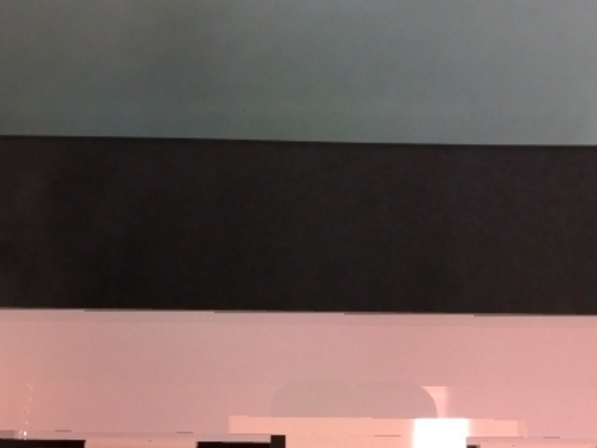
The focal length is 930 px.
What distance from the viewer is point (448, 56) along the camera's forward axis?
2.503 ft

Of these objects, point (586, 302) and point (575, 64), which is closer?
point (586, 302)

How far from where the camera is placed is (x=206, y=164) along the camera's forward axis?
0.236 meters

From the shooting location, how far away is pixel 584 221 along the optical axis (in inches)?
9.05

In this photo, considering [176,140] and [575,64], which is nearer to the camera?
[176,140]

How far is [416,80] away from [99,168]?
0.593m

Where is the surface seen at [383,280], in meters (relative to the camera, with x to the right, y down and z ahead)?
(0.020, 0.013, 0.224)

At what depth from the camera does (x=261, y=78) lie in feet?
2.616

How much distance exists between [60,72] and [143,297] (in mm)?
607

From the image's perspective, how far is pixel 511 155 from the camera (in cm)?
23.7

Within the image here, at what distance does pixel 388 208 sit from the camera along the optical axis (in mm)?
231

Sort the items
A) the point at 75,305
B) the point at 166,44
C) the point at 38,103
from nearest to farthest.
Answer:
the point at 75,305
the point at 166,44
the point at 38,103

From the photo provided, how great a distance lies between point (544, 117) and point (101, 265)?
2.296ft

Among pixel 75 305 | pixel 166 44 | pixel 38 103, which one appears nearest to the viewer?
pixel 75 305

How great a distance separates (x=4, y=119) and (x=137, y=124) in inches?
4.80

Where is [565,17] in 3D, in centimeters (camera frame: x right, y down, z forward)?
(20.2, -15.6, 71.1)

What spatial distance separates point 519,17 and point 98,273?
21.99 inches

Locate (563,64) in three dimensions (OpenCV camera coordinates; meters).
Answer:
(0.219, -0.132, 0.774)

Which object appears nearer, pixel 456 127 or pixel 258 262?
pixel 258 262

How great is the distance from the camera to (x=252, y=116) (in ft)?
2.820

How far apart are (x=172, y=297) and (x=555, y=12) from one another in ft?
1.839

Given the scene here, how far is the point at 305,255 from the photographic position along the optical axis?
0.226m

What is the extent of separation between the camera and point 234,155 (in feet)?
0.777
